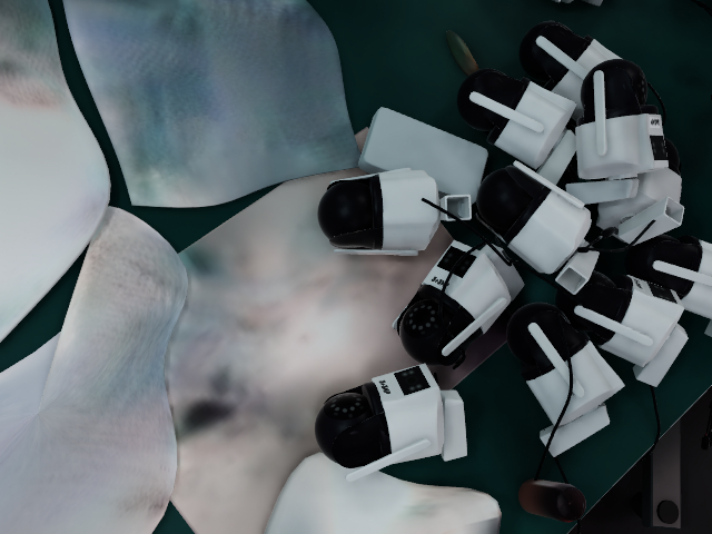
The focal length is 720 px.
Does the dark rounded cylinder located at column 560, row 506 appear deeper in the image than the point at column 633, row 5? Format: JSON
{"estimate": false}

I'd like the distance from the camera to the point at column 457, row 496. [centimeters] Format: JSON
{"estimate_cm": 99.7}

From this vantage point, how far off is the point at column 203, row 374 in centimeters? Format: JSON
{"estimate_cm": 99.4}

